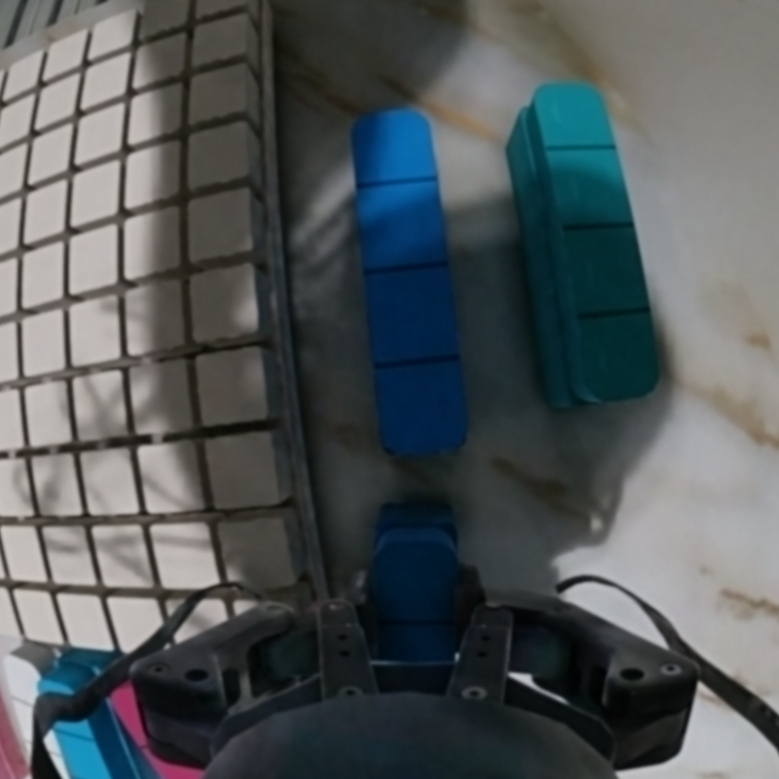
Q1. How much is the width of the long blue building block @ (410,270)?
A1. roughly 1.1 inches

